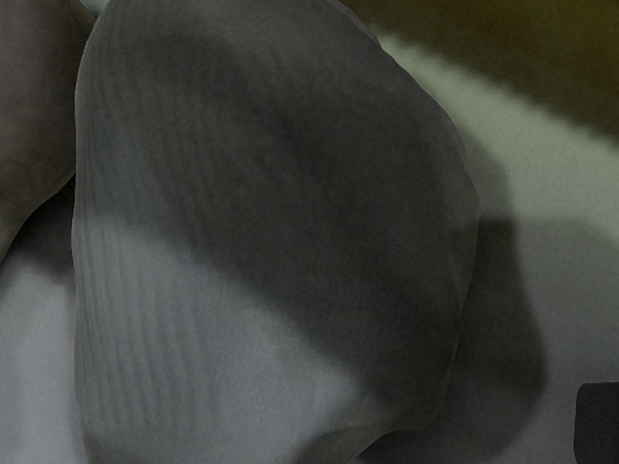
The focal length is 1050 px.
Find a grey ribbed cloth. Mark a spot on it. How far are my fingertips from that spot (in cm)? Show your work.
Where the fingertips would meet: pixel (254, 412), depth ≈ 14.1 cm
Grey ribbed cloth: pixel (290, 336), depth ≈ 15.4 cm
Forward = object depth - fingertip depth = 15.4 - 14.1 = 1.3 cm
Right of the fingertips ≈ 0.6 cm
Down from the fingertips ≈ -0.9 cm
Straight-line distance = √(forward² + right² + down²) = √(1.3² + 0.6² + (-0.9)²) = 1.7 cm
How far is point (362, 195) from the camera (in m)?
0.157
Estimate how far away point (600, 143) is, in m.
0.216
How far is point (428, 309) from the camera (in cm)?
16.2
